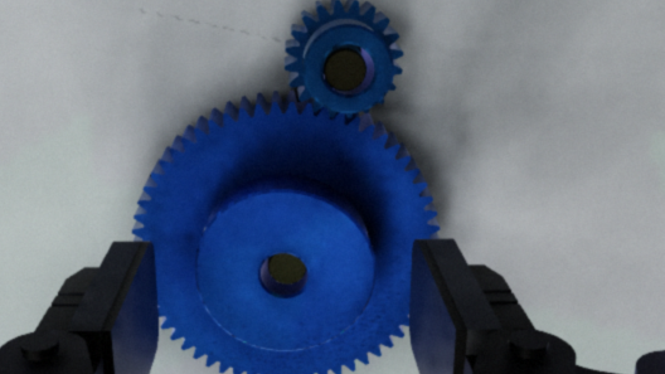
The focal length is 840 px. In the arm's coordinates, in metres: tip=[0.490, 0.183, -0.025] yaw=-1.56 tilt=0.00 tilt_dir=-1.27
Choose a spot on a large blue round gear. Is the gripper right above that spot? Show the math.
Large blue round gear: pixel (223, 176)
Spot straight below the gripper: (282, 274)
Offset right in the picture ≈ -0.011 m
Offset up in the picture ≈ 0.017 m
Picture right, in the arm's axes = (cos(yaw), sin(yaw)) = (cos(-1.56), sin(-1.56)) = (0.011, -1.000)
Picture up, in the arm's axes = (-sin(yaw), cos(yaw)) = (1.000, 0.011)
Move = offset right × picture right + offset up × picture up = -0.011 × (0.011, -1.000) + 0.017 × (1.000, 0.011) = (0.017, 0.011) m
New position = tip + move = (0.490, 0.183) + (0.017, 0.011) = (0.507, 0.194) m
Length of the move = √(0.017² + 0.011²) = 0.02025 m
Lined up (within 0.02 m)? 0.02025 ≥ 0.02, so no
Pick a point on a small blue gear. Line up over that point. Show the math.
Small blue gear: pixel (307, 61)
Spot straight below the gripper: (282, 274)
Offset right in the picture ≈ 0.005 m
Offset up in the picture ≈ 0.041 m
Picture right, in the arm's axes = (cos(yaw), sin(yaw)) = (cos(-1.56), sin(-1.56)) = (0.011, -1.000)
Picture up, in the arm's axes = (-sin(yaw), cos(yaw)) = (1.000, 0.011)
Move = offset right × picture right + offset up × picture up = 0.005 × (0.011, -1.000) + 0.041 × (1.000, 0.011) = (0.041, -0.005) m
New position = tip + move = (0.490, 0.183) + (0.041, -0.005) = (0.531, 0.178) m
Length of the move = √(0.041² + (-0.005)²) = 0.041 m
Lined up before the move (within 0.02 m)? 0.041 ≥ 0.02, so no
